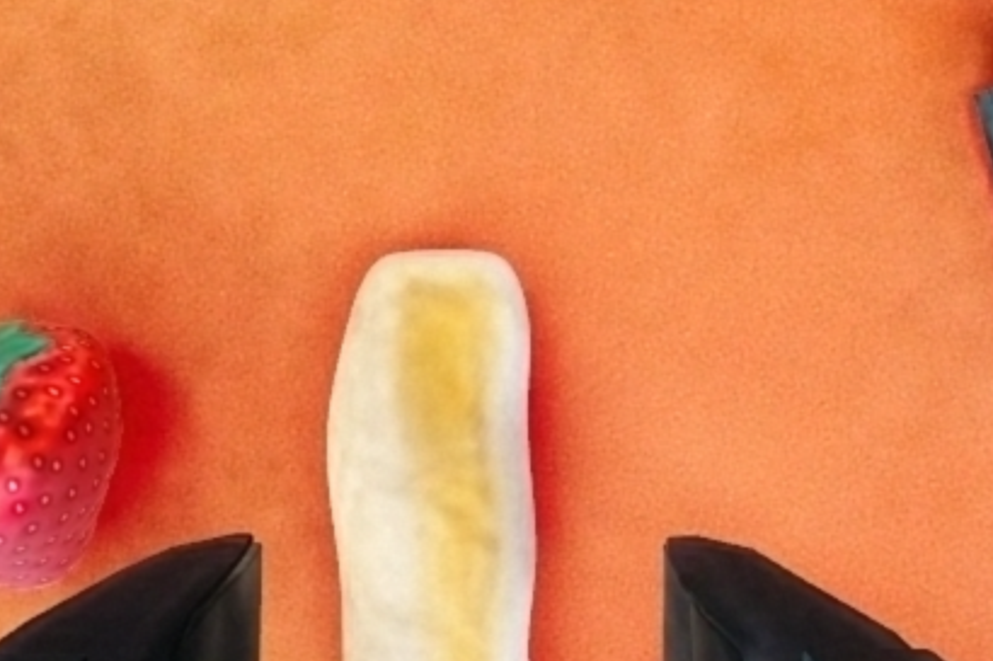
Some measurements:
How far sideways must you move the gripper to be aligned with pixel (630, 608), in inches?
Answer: About 1.2 in right.
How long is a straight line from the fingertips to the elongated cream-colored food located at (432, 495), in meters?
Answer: 0.020 m, roughly.
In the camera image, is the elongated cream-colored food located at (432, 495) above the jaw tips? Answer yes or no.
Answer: Yes.
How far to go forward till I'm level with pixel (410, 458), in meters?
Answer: That'd be 0.015 m.
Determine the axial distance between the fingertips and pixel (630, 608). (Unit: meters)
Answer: Something like 0.037 m.
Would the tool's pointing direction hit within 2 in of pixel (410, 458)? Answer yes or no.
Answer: yes
